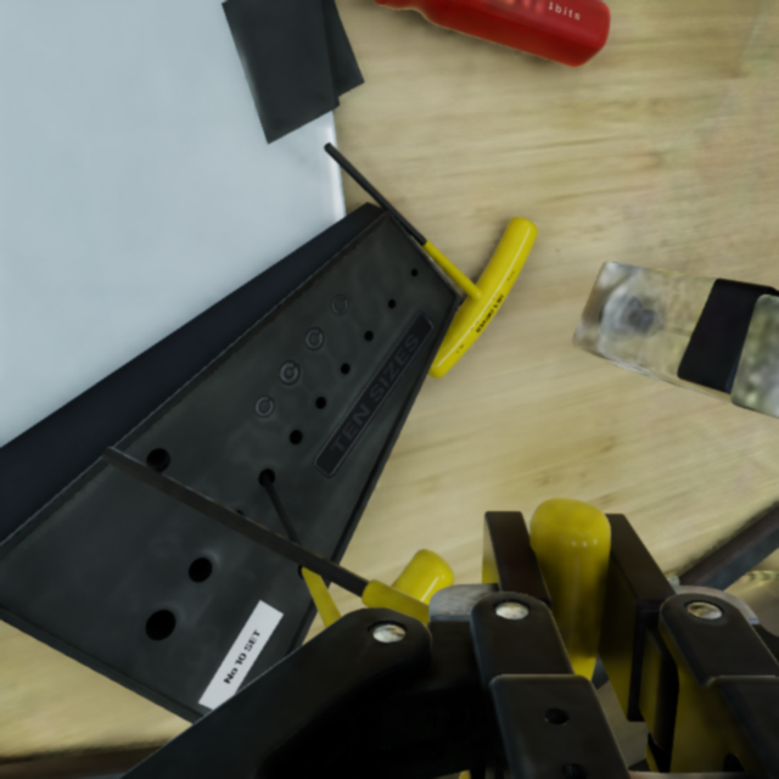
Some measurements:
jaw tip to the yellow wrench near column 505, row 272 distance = 21.8 cm
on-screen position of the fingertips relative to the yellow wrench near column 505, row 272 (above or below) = below
